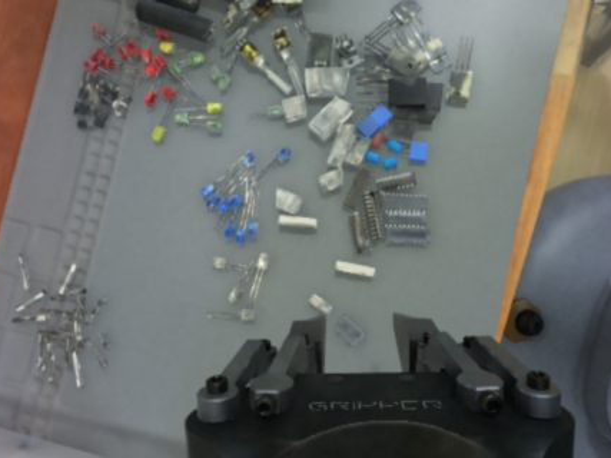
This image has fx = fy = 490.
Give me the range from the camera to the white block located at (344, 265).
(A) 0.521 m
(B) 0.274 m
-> B
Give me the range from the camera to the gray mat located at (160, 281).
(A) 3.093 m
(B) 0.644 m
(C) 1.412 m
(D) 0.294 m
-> D
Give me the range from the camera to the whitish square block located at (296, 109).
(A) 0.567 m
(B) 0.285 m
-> B
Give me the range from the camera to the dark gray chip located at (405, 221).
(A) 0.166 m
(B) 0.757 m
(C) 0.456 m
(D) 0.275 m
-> D
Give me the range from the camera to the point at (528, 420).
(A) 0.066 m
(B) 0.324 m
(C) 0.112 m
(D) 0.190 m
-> C
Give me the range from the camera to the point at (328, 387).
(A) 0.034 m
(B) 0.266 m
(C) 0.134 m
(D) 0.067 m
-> C
